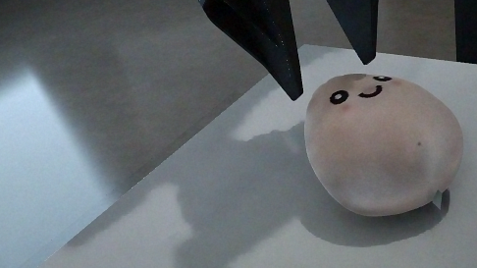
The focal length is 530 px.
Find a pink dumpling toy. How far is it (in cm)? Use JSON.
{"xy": [390, 131], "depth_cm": 28.8}
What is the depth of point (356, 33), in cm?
34.4
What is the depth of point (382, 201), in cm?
29.3
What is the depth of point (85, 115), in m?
2.134
